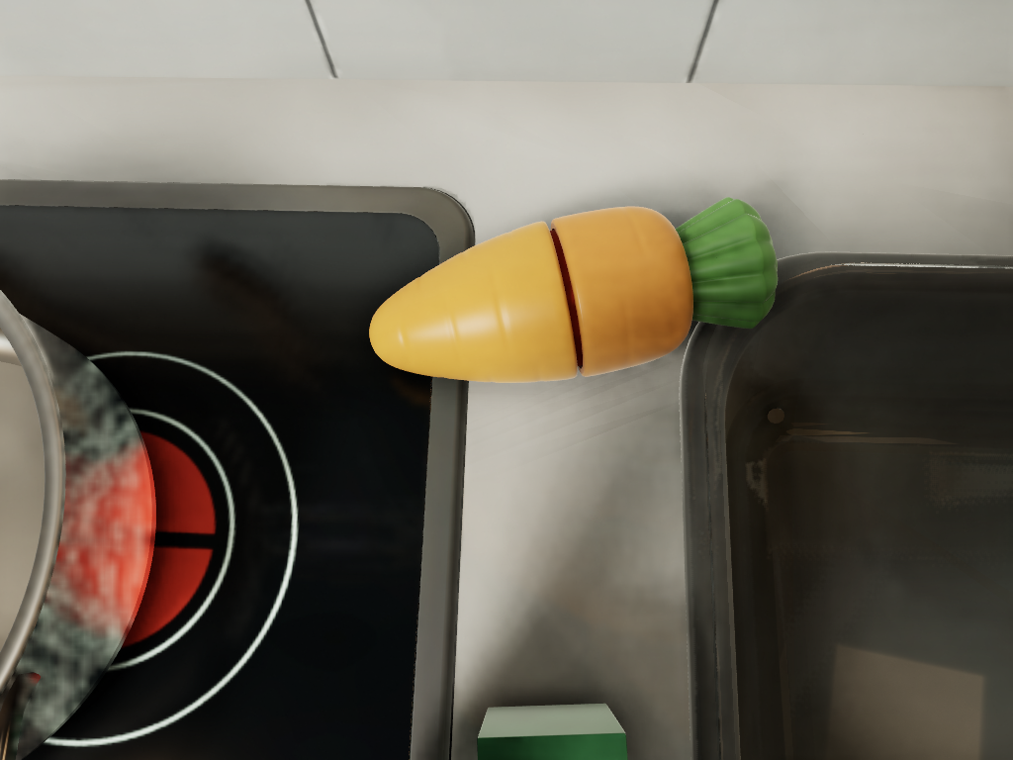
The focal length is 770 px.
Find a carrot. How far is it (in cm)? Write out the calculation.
Pixel: (440, 319)
Endpoints: (459, 253), (484, 381)
Size in the image = sqrt((484 - 459)^2 + (381 - 253)^2) = 130 px
Actual size ≈ 2.9 cm
Depth = focal length * actual size / size in the image = 770 * 2.9 / 130 = 17.2 cm
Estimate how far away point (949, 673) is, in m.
0.225
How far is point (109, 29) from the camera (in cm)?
20.0
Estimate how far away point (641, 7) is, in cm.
18.6
